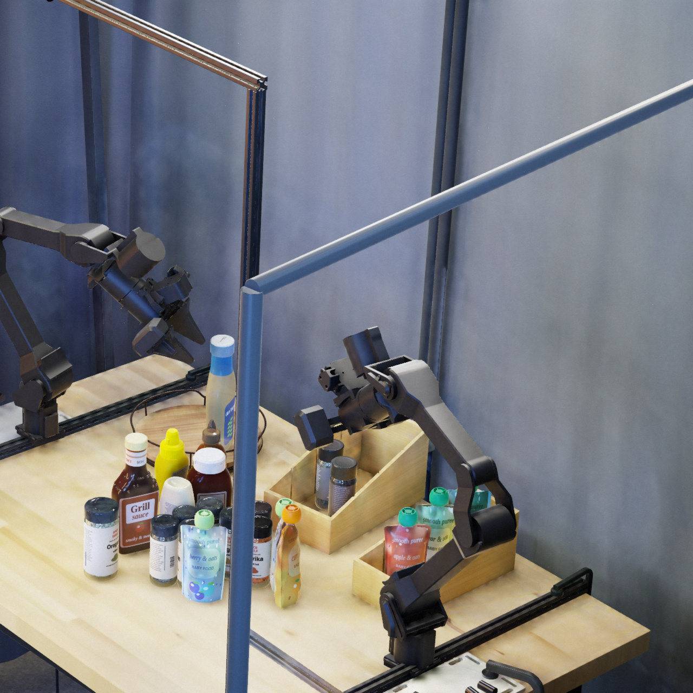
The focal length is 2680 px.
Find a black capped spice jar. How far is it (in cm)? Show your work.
Position in the image: (100, 568)
Opposite edges: (83, 549), (118, 549)
Apparent size = 118 − 83 = 35 px
Physical size ≈ 5.5 cm
Distance = focal length × physical size / apparent size = 2680 × 5.5 / 35 = 421.1 cm
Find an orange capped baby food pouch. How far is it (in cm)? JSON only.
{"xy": [290, 544], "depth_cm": 421.2}
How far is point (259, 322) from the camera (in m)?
2.75
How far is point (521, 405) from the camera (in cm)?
465.7
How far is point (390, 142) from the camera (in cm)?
470.9
